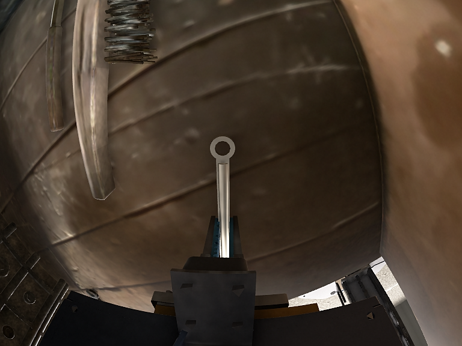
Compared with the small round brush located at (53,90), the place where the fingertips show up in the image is lower.
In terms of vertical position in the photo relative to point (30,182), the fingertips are further down.
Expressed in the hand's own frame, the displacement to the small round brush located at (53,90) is 6.3 inches left, 5.1 inches up and 0.2 inches forward.
